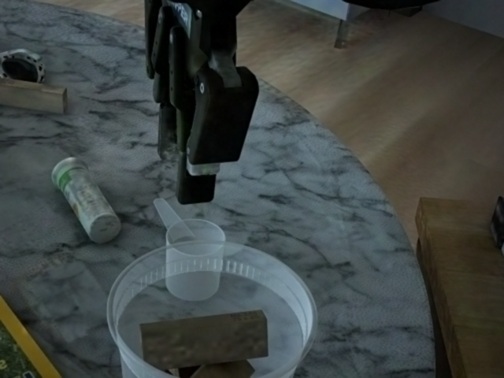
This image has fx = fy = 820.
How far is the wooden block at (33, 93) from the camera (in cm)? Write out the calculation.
Real size ≈ 2.8 cm
Edge pixels: (31, 109), (35, 82)
Apparent size = sqrt((35 - 31)^2 + (109 - 82)^2) = 27 px
Distance = focal length * real size / apparent size = 820 * 2.8 / 27 = 85.0 cm
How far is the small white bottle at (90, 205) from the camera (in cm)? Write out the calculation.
Real size ≈ 2.8 cm
Edge pixels: (76, 215), (104, 197)
Apparent size = sqrt((104 - 76)^2 + (215 - 197)^2) = 33 px
Distance = focal length * real size / apparent size = 820 * 2.8 / 33 = 69.6 cm
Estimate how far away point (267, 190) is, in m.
0.79
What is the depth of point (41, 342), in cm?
60.1
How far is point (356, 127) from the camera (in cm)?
239.9
